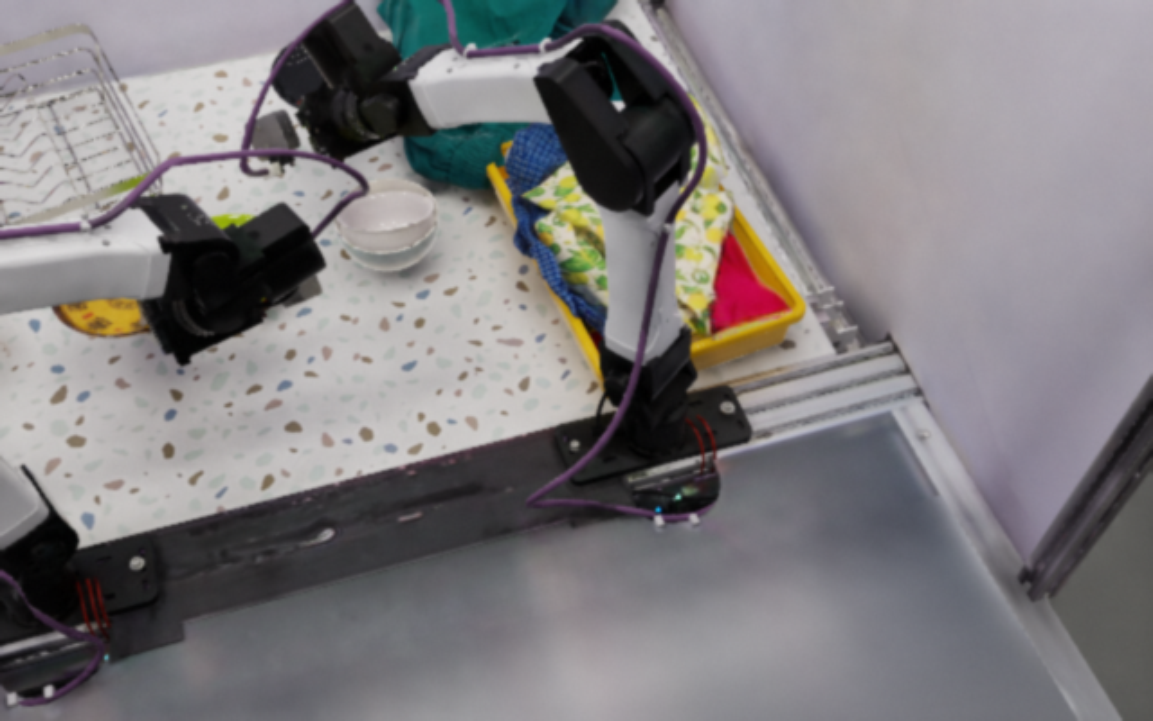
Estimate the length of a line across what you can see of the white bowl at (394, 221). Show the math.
True size ≈ 10.7 cm
Endpoints: (337, 221), (431, 221)
Size in the image = 431 − 337 = 94 px
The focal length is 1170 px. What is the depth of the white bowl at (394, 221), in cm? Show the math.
Distance from the camera = focal length × true size ÷ size in the image = 1170 × 10.7 ÷ 94 = 133.2 cm
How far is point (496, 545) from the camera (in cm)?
114.6
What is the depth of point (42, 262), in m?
0.83
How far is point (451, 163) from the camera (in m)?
1.39
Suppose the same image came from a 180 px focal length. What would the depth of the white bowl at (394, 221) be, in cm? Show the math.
Distance from the camera = focal length × true size ÷ size in the image = 180 × 10.7 ÷ 94 = 20.5 cm
